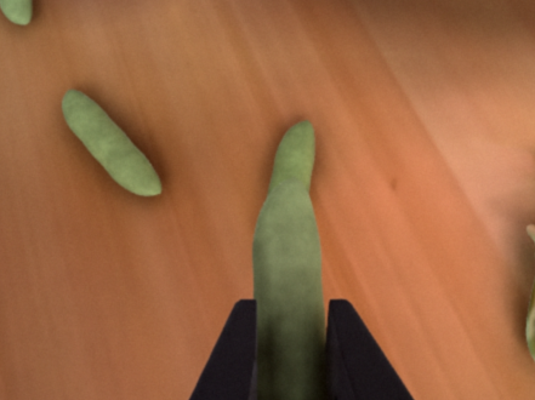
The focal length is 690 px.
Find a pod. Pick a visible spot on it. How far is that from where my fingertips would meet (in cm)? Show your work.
Where the fingertips would meet: pixel (292, 323), depth: about 11.6 cm
Pod: pixel (77, 103), depth: about 23.4 cm
Forward = object depth - fingertip depth = 23.4 - 11.6 = 11.8 cm
Right of the fingertips: about -6.8 cm
Down from the fingertips: about -5.1 cm
Straight-line distance = sqrt(forward^2 + right^2 + down^2) = sqrt(11.8^2 + (-6.8)^2 + (-5.1)^2) = 14.5 cm
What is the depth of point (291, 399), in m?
0.11
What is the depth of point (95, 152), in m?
0.23
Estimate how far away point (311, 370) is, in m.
0.12
